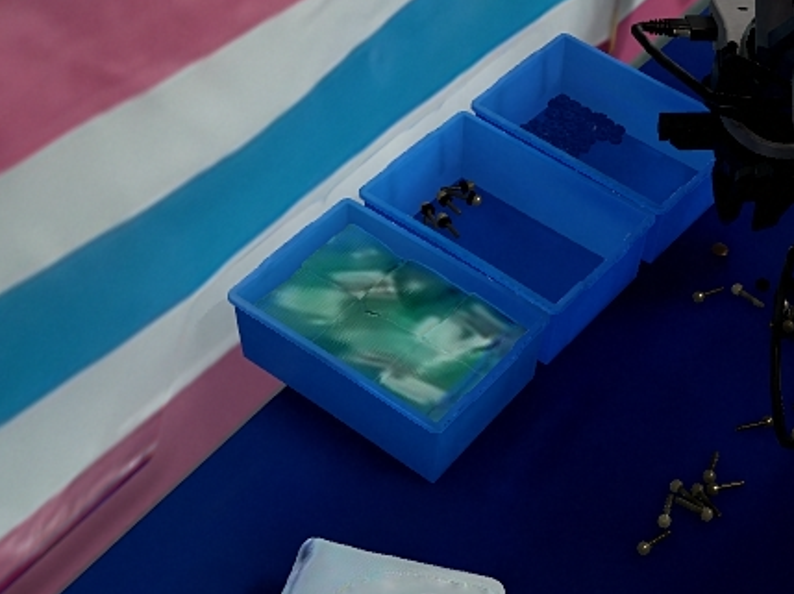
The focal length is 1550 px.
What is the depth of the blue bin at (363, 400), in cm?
79.7
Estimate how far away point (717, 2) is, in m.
0.832
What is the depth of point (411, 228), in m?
0.825
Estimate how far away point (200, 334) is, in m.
0.805
